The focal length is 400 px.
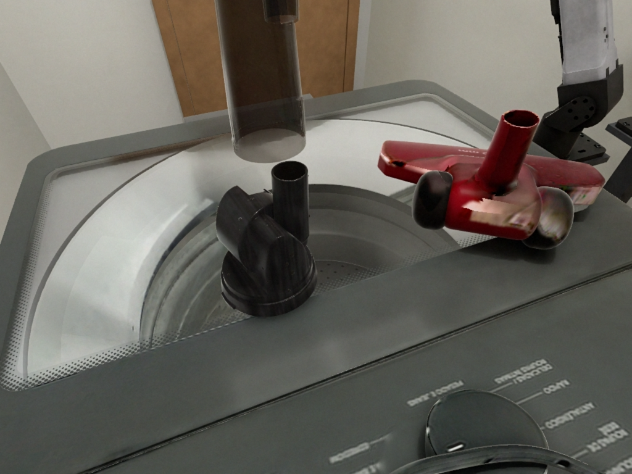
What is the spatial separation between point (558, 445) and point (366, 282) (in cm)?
17.7

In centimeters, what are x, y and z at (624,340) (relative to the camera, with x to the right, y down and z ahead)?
(22.8, 7.7, 29.4)

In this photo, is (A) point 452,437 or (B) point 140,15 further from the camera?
(B) point 140,15

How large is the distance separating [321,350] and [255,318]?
0.063 metres

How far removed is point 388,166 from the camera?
17.10 inches

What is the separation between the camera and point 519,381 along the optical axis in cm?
27.5

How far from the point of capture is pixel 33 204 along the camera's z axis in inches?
18.04

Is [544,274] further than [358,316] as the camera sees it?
Yes

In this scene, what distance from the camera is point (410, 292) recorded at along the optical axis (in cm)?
34.8

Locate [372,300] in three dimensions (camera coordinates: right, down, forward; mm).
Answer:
(49, 54, 343)

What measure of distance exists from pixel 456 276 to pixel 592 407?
0.137m

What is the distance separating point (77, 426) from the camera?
27.3 cm

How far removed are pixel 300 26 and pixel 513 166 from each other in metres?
1.858

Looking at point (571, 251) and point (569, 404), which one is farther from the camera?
point (571, 251)

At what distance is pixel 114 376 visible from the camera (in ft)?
0.977

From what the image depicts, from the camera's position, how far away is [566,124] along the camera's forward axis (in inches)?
23.52

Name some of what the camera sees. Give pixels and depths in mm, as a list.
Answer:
- black power cord (569, 465): 200 mm
- smoky plastic container (265, 128): 475 mm

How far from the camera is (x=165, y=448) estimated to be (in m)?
0.261
